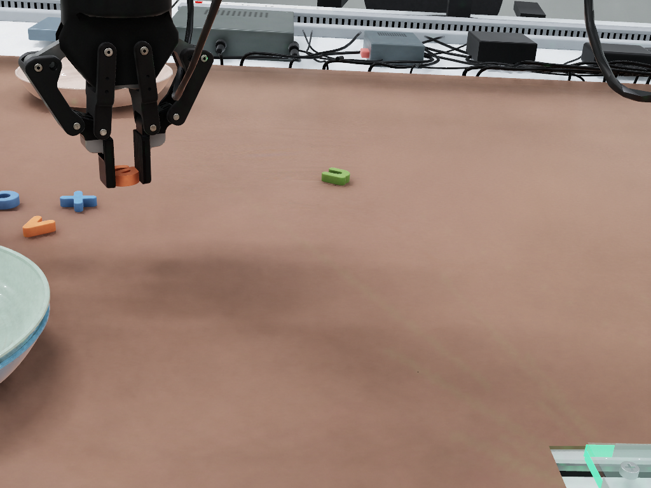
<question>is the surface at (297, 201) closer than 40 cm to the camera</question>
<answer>No</answer>
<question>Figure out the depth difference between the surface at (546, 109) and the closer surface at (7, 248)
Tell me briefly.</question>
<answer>The surface at (546, 109) is 59.5 cm farther back.</answer>
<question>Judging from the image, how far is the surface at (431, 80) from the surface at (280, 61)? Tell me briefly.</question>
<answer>roughly 27.2 cm</answer>
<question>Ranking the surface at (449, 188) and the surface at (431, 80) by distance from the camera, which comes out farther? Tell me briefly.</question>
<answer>The farther one is the surface at (431, 80).</answer>
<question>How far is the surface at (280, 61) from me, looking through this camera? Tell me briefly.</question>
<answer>It's about 138.5 cm away.</answer>
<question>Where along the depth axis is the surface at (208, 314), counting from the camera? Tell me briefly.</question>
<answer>Close to 57.1 cm.</answer>
